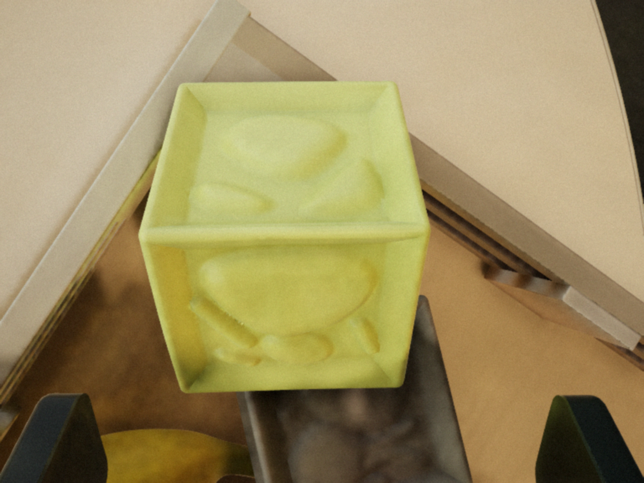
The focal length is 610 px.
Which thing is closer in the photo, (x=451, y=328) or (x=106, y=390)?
(x=106, y=390)

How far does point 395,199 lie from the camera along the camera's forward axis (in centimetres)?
12.0

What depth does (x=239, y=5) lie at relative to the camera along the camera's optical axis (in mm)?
152

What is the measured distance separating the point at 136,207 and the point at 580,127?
6.62 inches

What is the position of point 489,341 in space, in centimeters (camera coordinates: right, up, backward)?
(6.3, -3.8, -22.8)

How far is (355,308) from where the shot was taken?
0.423ft

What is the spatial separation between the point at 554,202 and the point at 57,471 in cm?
20.2

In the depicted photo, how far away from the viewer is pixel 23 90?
0.19 metres

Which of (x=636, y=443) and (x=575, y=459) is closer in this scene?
(x=575, y=459)

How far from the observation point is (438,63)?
0.727 ft

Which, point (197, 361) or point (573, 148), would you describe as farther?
point (573, 148)

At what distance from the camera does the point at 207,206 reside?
120mm

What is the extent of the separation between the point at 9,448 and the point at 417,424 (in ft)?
0.43

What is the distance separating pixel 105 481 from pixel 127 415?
0.333 ft

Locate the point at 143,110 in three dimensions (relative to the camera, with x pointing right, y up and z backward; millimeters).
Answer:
(-44, 32, -150)

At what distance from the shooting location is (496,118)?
22.8 cm

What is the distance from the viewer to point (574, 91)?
0.767 ft
